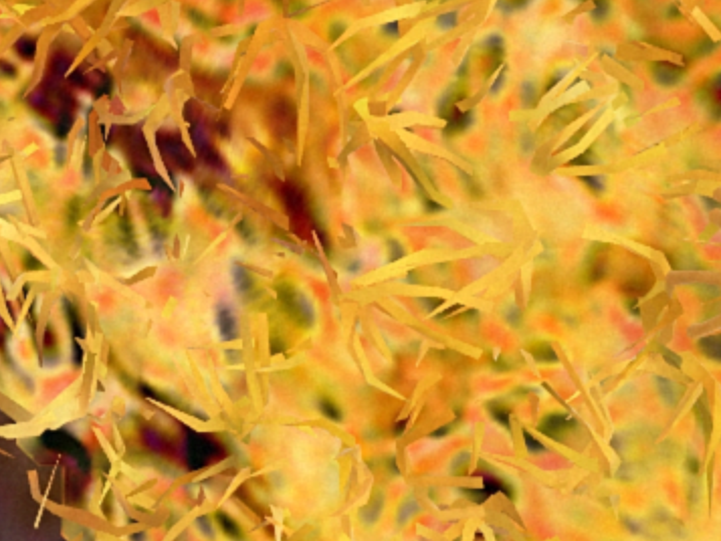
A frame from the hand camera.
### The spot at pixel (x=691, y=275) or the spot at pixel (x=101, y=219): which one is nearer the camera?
the spot at pixel (x=691, y=275)

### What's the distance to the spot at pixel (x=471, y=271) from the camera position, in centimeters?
~17.1 cm

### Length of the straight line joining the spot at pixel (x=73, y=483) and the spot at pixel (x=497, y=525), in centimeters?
~7.2 cm

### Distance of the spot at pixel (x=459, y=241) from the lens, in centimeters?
~17.3 cm

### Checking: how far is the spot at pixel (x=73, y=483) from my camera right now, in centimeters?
~19.4 cm

